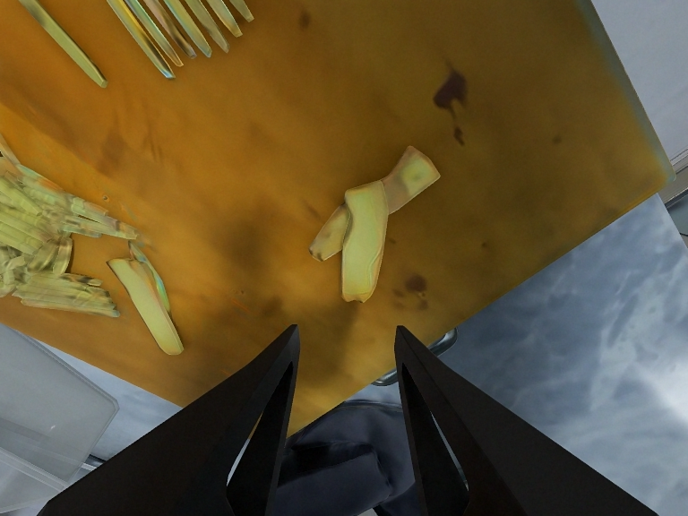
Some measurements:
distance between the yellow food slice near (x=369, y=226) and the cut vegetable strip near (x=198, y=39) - 106 millimeters
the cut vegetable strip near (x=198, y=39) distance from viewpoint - 99 millimeters
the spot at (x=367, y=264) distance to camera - 142 millimeters
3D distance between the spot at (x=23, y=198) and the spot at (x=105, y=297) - 67 millimeters
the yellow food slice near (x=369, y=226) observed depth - 130 millimeters
